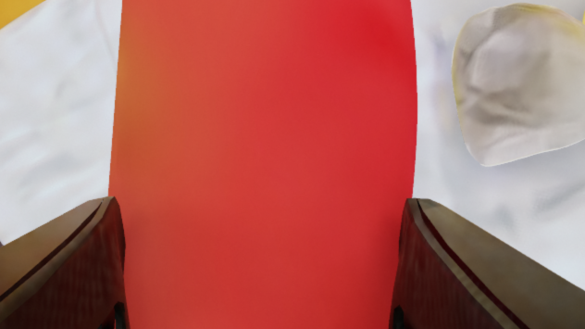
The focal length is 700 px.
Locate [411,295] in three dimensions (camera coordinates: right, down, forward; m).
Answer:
(0.011, 0.012, 0.066)

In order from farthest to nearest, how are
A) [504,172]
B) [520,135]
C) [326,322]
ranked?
[504,172], [520,135], [326,322]

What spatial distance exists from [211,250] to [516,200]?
18.9 centimetres

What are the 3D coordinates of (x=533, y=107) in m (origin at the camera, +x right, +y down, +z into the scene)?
(0.077, -0.018, 0.227)

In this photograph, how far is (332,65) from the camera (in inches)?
3.38

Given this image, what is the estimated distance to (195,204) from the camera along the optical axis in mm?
81

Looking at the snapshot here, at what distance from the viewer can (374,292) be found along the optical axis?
78 mm

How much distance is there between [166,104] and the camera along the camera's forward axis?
0.09 metres

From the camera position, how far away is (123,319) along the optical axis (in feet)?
0.24

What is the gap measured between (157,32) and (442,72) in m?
0.19

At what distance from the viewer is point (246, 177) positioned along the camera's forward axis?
0.08 metres

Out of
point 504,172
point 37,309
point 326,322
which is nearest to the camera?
point 37,309

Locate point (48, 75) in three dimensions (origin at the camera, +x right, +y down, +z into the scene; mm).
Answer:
(-99, -36, 279)

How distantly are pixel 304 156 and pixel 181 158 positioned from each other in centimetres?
1.5

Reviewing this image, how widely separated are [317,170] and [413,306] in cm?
2.2

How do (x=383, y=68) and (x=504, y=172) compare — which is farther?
(x=504, y=172)

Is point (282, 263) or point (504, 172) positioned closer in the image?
point (282, 263)

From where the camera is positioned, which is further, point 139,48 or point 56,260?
point 139,48

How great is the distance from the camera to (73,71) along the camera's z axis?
10.97 inches

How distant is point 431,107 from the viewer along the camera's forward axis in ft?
0.85

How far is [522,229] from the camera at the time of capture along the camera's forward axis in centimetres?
24.4

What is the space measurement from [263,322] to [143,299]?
0.046 ft
